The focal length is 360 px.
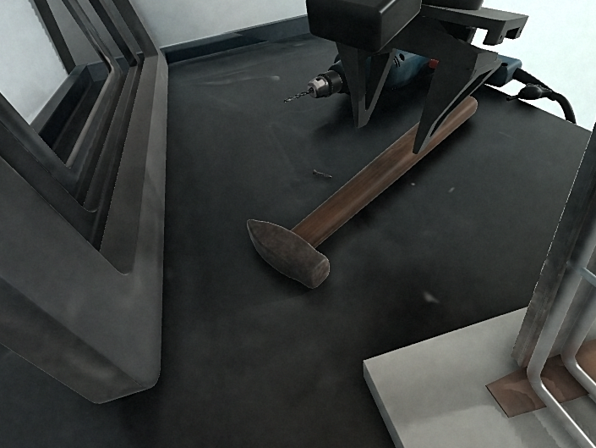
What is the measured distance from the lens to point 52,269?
0.169m

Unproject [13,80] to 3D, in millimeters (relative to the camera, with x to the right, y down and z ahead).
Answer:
(-402, -201, 436)

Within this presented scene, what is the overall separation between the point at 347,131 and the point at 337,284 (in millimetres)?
216

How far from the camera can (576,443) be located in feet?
0.609

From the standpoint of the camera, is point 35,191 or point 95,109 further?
point 95,109

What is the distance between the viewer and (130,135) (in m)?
0.396

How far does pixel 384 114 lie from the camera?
17.41 inches

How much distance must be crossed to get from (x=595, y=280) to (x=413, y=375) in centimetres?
9.9

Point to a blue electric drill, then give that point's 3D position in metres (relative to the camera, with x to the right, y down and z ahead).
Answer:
(531, 92), at (0.257, -0.154, 0.416)

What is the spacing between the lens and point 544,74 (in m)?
1.052

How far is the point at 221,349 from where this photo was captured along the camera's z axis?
9.65 inches

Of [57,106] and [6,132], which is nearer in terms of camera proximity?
[6,132]

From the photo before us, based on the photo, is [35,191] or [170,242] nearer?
[35,191]

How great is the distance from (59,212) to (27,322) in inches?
4.94

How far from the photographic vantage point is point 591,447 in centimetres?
17.7

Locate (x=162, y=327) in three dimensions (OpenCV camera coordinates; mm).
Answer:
(-97, 67, 259)

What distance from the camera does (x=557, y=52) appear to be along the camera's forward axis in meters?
1.016

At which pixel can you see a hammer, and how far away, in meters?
(353, 196), 0.309 meters

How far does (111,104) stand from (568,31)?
3.851 ft
